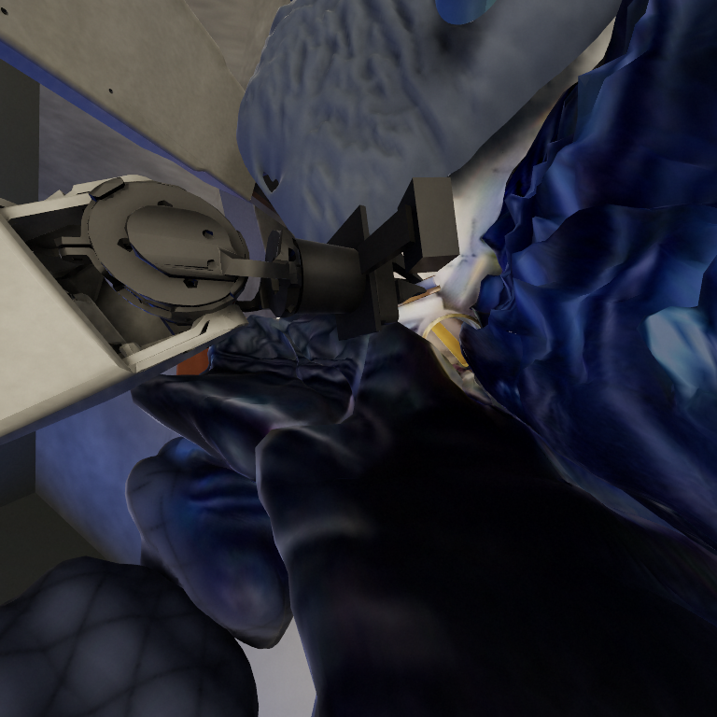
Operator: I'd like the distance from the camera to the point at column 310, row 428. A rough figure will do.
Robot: Roughly 0.19 m
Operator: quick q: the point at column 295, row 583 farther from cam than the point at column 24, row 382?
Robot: Yes
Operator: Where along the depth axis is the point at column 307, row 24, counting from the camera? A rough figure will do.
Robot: Roughly 0.24 m
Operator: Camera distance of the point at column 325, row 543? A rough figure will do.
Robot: Roughly 0.15 m
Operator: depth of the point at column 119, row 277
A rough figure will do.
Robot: Roughly 0.10 m
